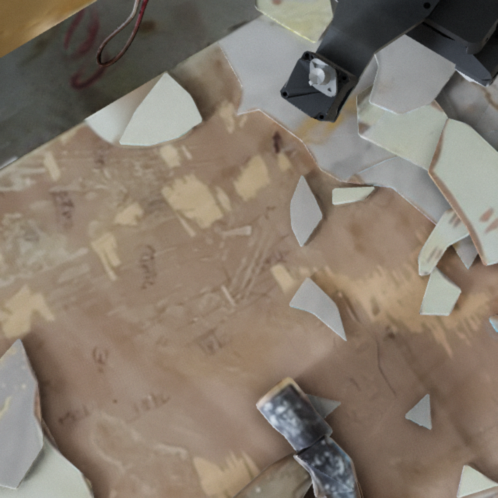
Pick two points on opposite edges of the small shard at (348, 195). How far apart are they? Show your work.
Actual size ≈ 2.1 cm
Edge pixels: (332, 196), (370, 194)
Apparent size = √((370 − 332)² + (196 − 194)²) = 38 px
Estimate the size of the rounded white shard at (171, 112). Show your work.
Actual size ≈ 4.0 cm
Edge pixels: (145, 145), (187, 92)
Apparent size = √((187 − 145)² + (145 − 92)²) = 68 px
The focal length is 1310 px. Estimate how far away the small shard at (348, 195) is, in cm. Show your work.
Depth = focal length × actual size ÷ apparent size = 1310 × 2.1 ÷ 38 = 72.4 cm
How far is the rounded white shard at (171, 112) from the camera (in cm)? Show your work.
Depth = focal length × actual size ÷ apparent size = 1310 × 4.0 ÷ 68 = 77.1 cm
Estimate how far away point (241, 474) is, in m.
0.698
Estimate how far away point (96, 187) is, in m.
0.750
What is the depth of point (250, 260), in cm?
72.9
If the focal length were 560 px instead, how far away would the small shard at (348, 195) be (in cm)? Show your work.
Depth = focal length × actual size ÷ apparent size = 560 × 2.1 ÷ 38 = 30.9 cm
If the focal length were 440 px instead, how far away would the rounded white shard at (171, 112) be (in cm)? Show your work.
Depth = focal length × actual size ÷ apparent size = 440 × 4.0 ÷ 68 = 25.9 cm
